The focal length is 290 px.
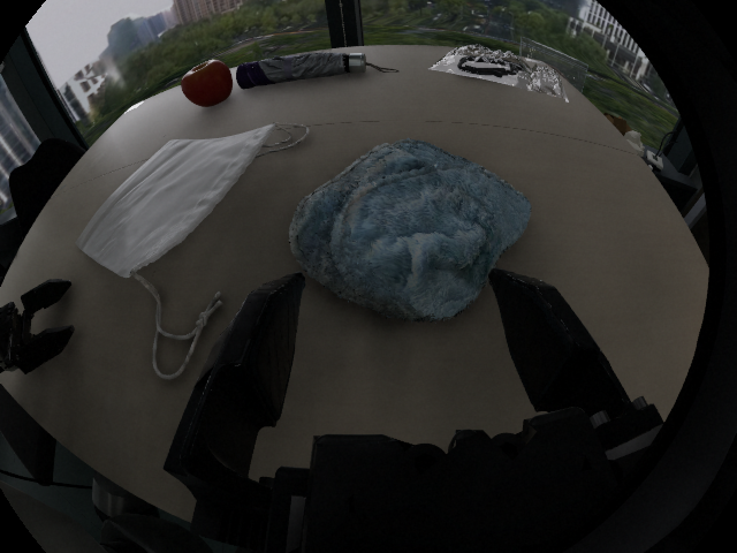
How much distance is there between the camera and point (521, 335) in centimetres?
8.3

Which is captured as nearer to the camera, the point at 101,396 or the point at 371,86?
the point at 101,396

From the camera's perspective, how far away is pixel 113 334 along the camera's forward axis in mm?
184

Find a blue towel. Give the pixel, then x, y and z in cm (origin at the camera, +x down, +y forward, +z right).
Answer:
(428, 216), at (-3.7, 17.4, 3.7)

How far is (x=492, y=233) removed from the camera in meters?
0.169

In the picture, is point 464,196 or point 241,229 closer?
point 464,196

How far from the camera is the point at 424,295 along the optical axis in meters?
0.156

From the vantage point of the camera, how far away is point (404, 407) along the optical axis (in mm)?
151

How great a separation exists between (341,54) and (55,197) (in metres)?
0.677

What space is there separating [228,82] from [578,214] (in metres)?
0.538

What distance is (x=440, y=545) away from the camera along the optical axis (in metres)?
0.018

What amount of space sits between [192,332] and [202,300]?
0.093 ft

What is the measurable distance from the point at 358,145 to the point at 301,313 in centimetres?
18.9

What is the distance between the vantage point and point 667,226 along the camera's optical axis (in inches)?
8.05

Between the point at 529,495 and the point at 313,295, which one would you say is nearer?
the point at 529,495

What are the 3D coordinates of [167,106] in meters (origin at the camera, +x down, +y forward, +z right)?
(-0.383, 0.472, -0.453)

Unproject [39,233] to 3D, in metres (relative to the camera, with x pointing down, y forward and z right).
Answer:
(-0.084, 0.303, -0.641)

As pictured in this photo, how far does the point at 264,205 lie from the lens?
244mm
